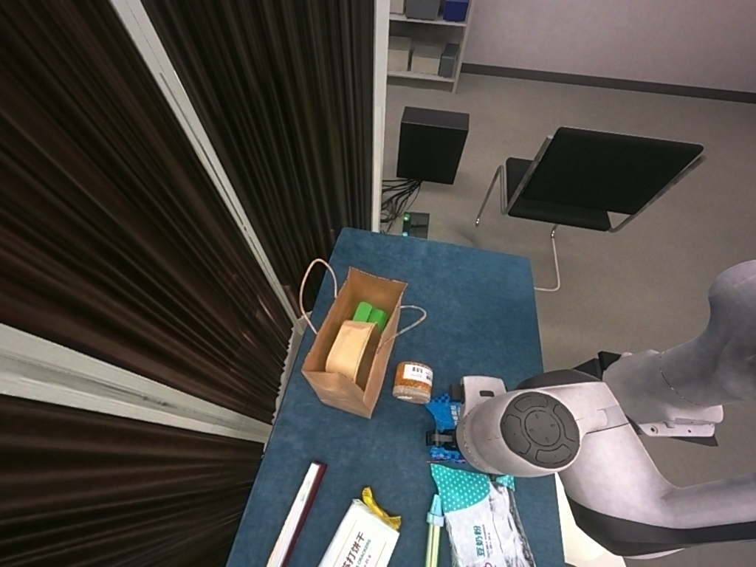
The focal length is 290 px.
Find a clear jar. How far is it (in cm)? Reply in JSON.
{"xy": [422, 381], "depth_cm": 60.9}
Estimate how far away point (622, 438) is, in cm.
30.6
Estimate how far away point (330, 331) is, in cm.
54.1
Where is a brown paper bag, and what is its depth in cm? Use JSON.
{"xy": [343, 398], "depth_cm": 53.4}
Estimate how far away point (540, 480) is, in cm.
58.5
